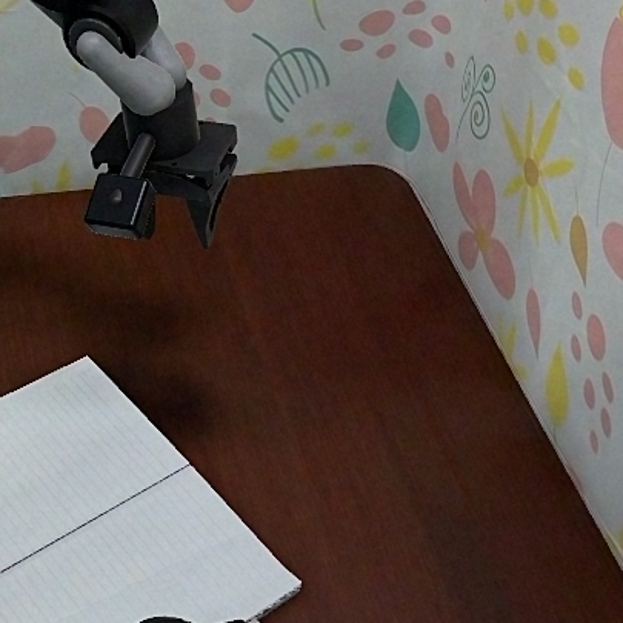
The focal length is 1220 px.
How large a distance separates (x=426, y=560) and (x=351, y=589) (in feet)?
0.232

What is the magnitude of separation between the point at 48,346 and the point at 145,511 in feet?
0.657

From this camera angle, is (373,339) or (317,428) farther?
(373,339)

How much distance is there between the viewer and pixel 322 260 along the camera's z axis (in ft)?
3.998

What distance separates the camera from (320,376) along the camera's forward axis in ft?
3.647

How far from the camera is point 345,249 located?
4.052ft

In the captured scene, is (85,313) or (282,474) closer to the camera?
(282,474)

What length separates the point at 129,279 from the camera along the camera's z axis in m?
1.159

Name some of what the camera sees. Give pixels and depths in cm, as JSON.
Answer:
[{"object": "white lined notebook", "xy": [66, 556], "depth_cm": 93.0}]

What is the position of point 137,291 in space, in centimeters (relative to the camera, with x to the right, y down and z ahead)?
(-16.4, -1.9, 115.0)

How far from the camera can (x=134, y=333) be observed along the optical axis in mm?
1113

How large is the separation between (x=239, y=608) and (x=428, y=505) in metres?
0.198

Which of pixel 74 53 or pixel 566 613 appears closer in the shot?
pixel 74 53

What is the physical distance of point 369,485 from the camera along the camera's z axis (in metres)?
1.035

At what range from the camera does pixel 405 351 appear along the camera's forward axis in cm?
115.0

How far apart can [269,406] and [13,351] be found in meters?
0.232

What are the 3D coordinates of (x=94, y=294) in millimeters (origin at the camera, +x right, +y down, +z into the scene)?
(-202, -16, 1138)

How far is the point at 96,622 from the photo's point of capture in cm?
89.6
